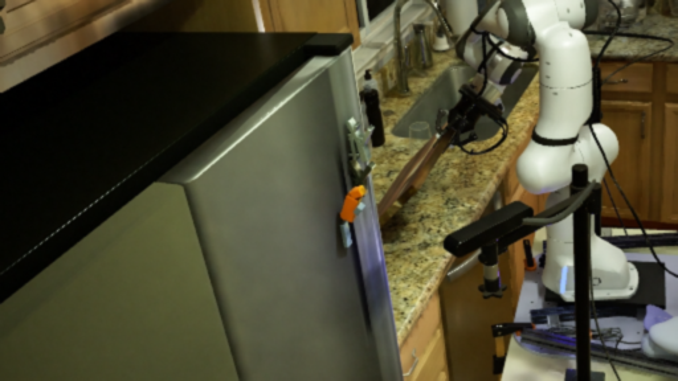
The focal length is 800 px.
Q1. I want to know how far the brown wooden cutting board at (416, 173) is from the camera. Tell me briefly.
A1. Around 7.0ft.

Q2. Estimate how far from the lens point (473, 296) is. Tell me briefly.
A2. Somewhere near 8.1ft.

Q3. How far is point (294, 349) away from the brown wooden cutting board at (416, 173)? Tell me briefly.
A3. They're about 3.3ft apart.

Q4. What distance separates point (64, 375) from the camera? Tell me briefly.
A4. Approximately 2.6ft.

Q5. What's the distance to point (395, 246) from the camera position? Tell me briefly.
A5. Estimated at 7.4ft.

